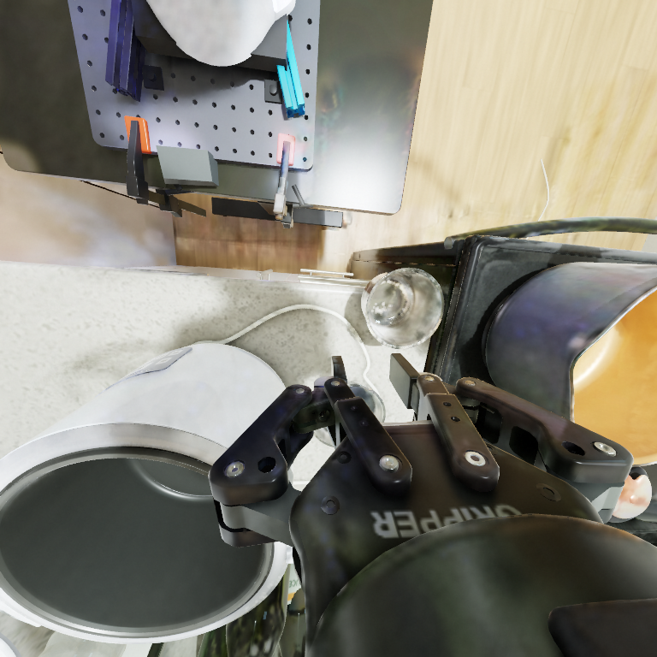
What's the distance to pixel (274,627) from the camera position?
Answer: 336 mm
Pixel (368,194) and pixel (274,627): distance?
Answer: 663 mm
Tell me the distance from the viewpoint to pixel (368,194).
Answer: 384 mm
